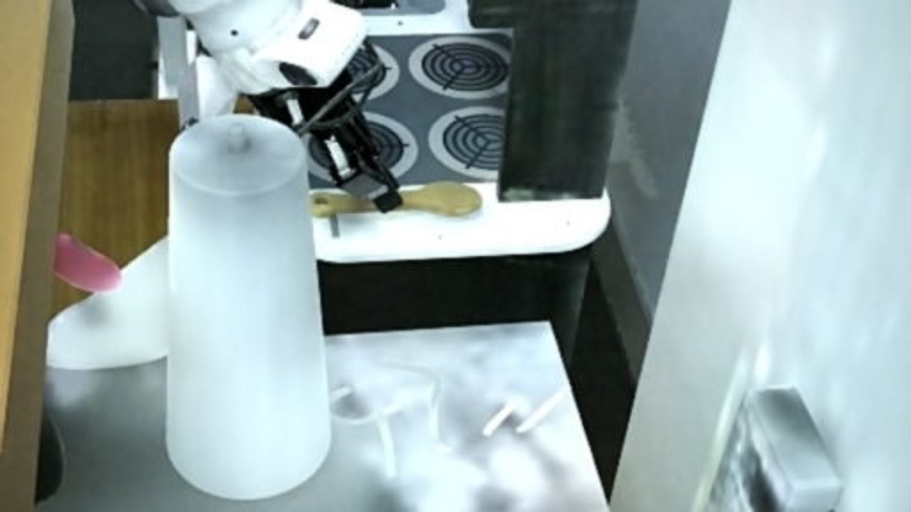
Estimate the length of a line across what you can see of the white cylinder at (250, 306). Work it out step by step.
Actual span ≈ 7.2 cm
Edges: (167, 306), (319, 306)
Apparent span = 319 - 167 = 152 px
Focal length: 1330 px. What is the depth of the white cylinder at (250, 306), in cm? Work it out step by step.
Depth = focal length * actual span / apparent span = 1330 * 7.2 / 152 = 63.0 cm
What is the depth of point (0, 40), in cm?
48.4
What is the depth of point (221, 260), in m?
0.592
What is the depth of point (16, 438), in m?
0.365
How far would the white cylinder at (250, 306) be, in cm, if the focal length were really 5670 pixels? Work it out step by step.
Depth = focal length * actual span / apparent span = 5670 * 7.2 / 152 = 268.6 cm
